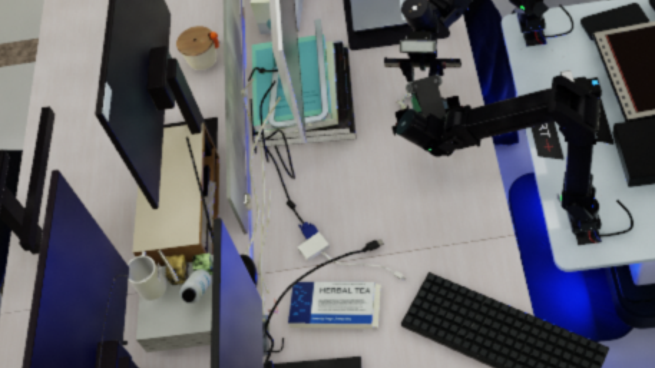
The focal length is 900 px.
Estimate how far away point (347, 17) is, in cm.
245.9
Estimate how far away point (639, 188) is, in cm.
209.6
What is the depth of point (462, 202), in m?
2.08
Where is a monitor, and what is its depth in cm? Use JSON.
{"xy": [281, 42], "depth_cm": 177.4}
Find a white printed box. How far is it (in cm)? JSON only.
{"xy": [317, 299], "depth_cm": 196.4}
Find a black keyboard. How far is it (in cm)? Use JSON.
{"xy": [447, 322], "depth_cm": 188.8}
